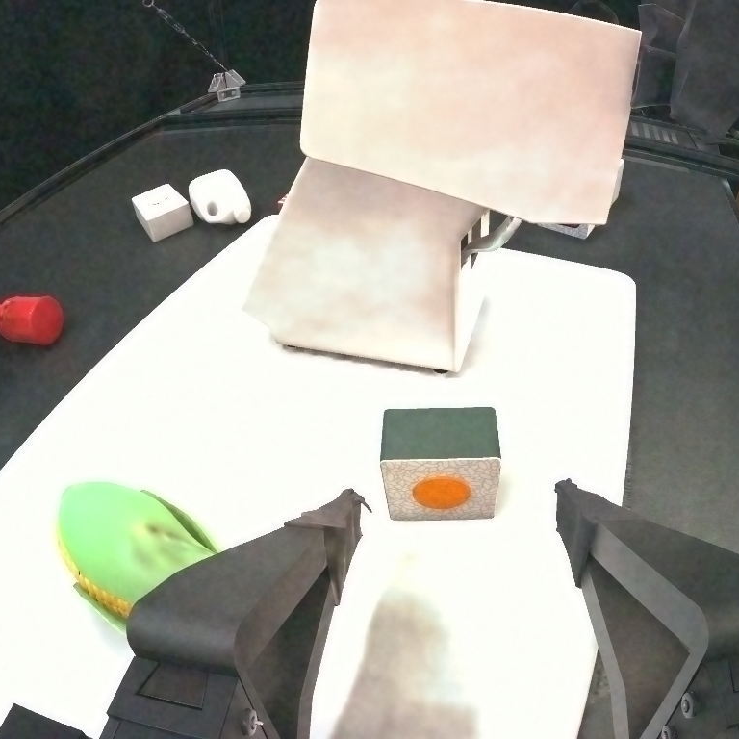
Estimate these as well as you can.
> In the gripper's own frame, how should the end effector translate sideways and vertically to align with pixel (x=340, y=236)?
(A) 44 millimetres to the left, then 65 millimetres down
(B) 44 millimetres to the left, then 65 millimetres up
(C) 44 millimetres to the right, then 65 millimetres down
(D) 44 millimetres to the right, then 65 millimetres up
B
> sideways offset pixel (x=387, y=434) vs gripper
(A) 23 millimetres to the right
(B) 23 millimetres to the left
B
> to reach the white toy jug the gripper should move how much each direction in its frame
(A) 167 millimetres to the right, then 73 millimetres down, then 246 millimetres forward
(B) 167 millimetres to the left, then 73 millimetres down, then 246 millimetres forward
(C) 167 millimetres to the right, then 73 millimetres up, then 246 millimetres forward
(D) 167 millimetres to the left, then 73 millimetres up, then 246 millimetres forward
D
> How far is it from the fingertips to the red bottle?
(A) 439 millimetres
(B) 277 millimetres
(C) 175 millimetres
B
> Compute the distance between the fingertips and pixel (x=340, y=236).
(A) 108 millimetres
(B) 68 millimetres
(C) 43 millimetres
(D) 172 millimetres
A
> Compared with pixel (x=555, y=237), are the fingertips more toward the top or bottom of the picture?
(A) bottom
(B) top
A
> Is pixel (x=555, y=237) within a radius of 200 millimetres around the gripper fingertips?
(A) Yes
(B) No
B
